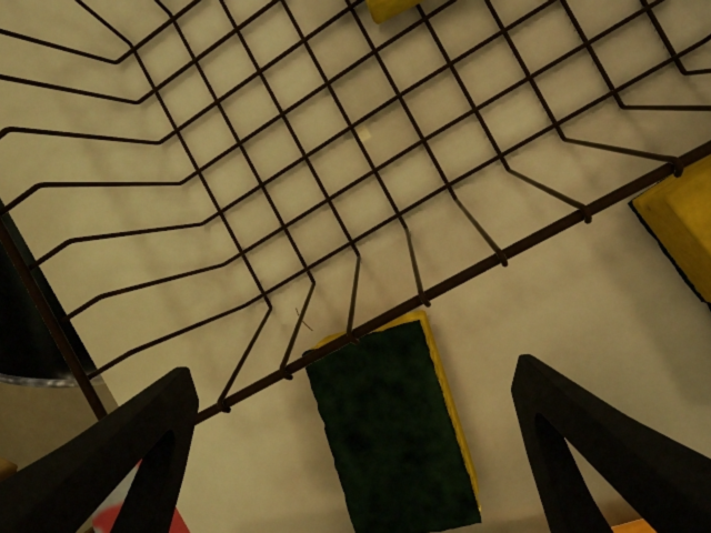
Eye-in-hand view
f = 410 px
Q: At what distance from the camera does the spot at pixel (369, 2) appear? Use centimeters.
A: 20.8 centimeters.
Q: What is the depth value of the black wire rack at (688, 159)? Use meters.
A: 0.129 meters.
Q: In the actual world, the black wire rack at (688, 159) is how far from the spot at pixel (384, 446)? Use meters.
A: 0.174 meters.
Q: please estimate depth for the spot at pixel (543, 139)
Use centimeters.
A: 21.3 centimeters.
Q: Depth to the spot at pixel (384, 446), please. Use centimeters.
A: 20.3 centimeters.
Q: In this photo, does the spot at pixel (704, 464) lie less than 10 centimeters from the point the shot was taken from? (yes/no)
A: Yes.
